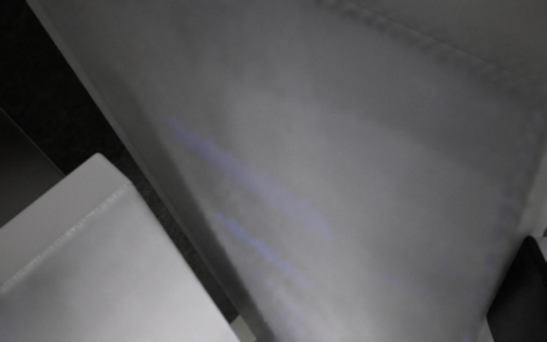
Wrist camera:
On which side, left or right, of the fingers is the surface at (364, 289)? From what I can see, right.
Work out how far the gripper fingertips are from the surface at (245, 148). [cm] Approximately 2.8 cm.
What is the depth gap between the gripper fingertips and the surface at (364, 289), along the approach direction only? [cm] The surface at (364, 289) is 1.0 cm ahead.
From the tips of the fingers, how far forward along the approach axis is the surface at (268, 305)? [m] It's 0.088 m.
